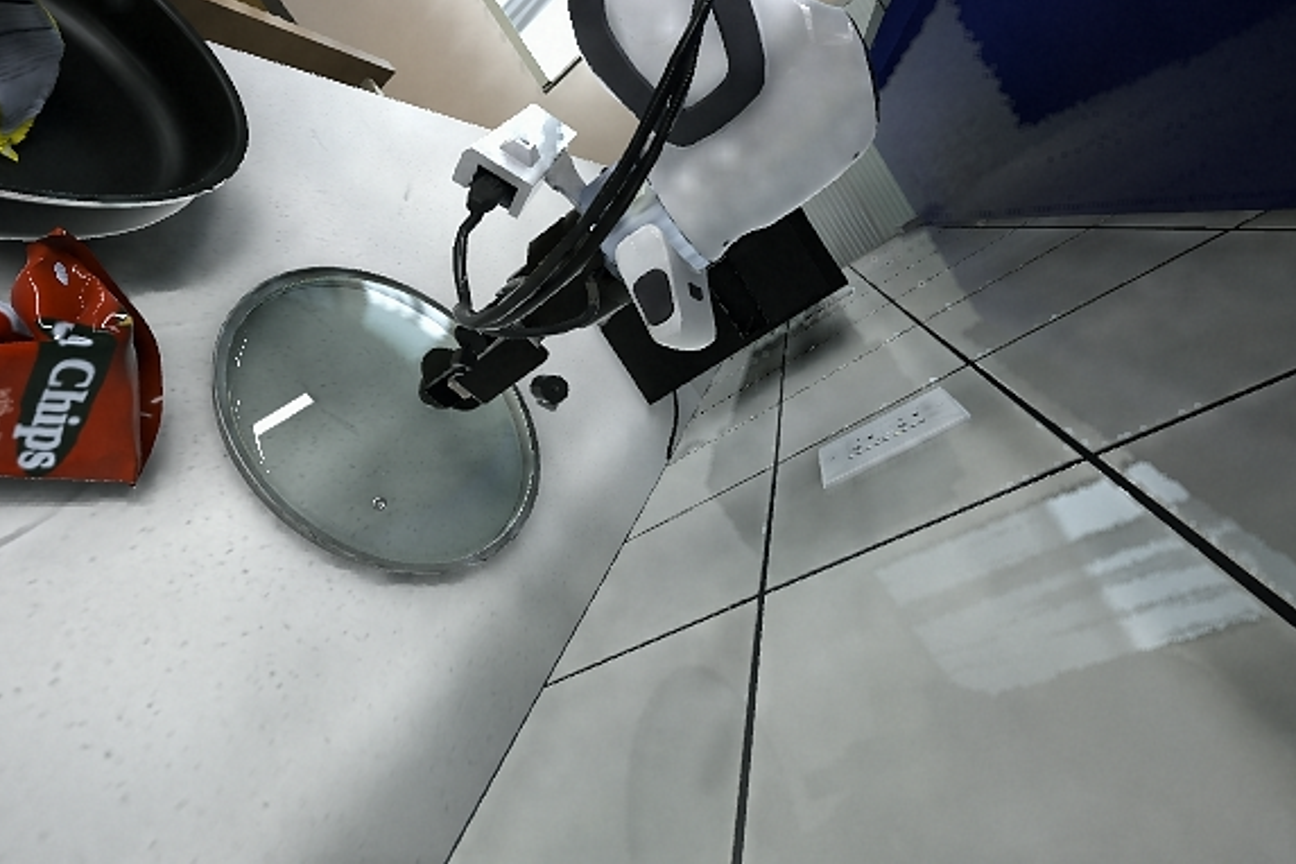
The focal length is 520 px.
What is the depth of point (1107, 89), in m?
0.473
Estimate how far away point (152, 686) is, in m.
0.241
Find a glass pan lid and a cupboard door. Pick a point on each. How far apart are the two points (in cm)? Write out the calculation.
Glass pan lid: pixel (365, 351), depth: about 39.5 cm
Cupboard door: pixel (883, 16), depth: about 68.5 cm
Offset across the image: about 68.2 cm
Depth offset = 68.5 - 39.5 = 29.0 cm
Distance = sqrt(offset across the image^2 + depth offset^2) = sqrt(68.2^2 + 29.0^2) = 74.1 cm
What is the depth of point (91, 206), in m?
0.276
